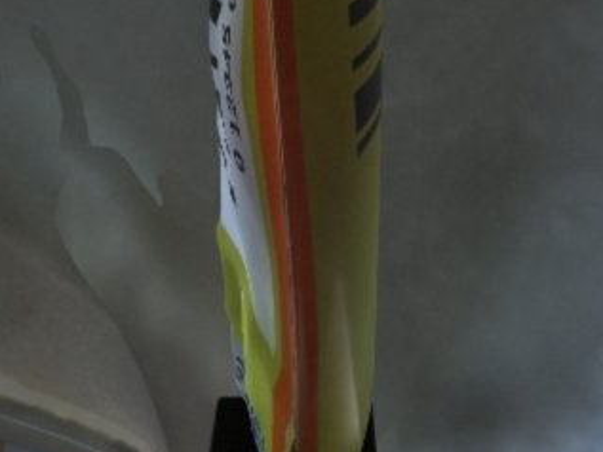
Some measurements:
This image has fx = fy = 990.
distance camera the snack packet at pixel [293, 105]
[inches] Maybe 3.3 inches.
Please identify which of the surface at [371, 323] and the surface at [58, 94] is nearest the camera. The closer one is the surface at [371, 323].
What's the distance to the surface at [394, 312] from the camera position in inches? 11.6 inches, roughly.
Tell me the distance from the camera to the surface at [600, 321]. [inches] It's roughly 10.2 inches from the lens.
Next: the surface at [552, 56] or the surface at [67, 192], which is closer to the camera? Should be the surface at [67, 192].
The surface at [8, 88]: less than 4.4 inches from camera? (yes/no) no
